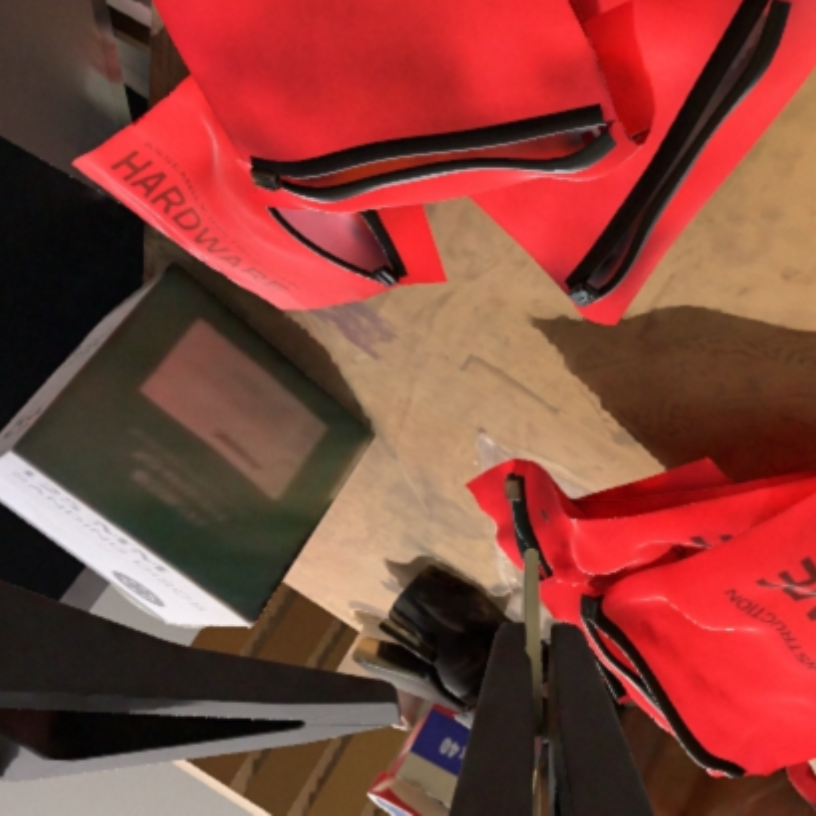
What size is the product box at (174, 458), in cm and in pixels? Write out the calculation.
Real size: about 17.2 cm
Edges: (63, 363), (294, 561)
Size in the image = sqrt((294 - 63)^2 + (561 - 363)^2) = 304 px
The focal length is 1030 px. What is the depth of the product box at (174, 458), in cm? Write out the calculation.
Depth = focal length * real size / size in the image = 1030 * 17.2 / 304 = 58.3 cm
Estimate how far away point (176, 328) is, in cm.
56.3
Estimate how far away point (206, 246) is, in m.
0.470
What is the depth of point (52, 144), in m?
1.502
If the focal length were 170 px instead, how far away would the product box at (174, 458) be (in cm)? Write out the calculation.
Depth = focal length * real size / size in the image = 170 * 17.2 / 304 = 9.6 cm
